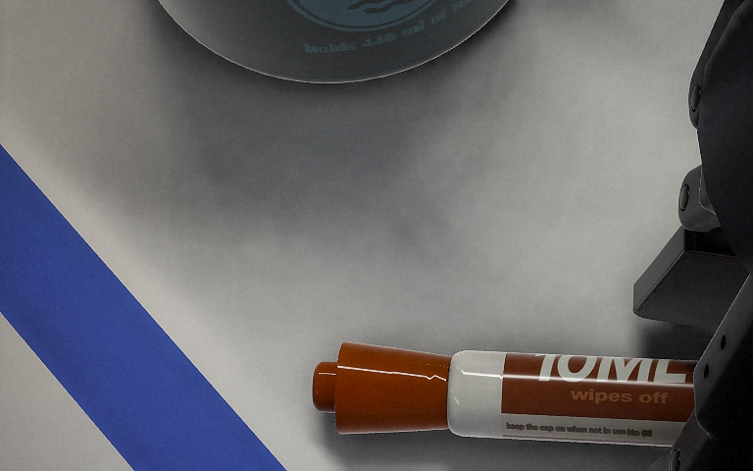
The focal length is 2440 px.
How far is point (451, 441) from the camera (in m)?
0.501
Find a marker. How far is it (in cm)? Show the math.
Pixel: (615, 401)
Edge pixels: (570, 441), (573, 355)
Span in pixels = sqrt((573 - 570)^2 + (441 - 355)^2) = 86 px
Actual span ≈ 1.7 cm
Depth = focal length * actual span / span in pixels = 2440 * 1.7 / 86 = 48.2 cm
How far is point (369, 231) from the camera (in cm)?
52.2
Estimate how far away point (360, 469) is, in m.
0.501
